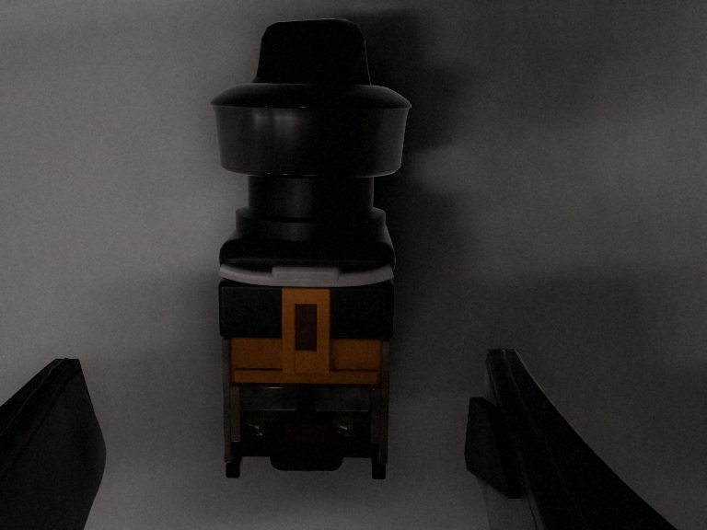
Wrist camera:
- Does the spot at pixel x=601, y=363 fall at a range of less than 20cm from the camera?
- Yep.
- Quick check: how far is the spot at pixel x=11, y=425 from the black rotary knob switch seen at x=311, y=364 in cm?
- I'd say 4.5cm.
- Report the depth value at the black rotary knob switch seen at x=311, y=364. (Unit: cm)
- Around 12.4cm.
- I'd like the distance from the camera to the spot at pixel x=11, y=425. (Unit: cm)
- 10.0cm, roughly.
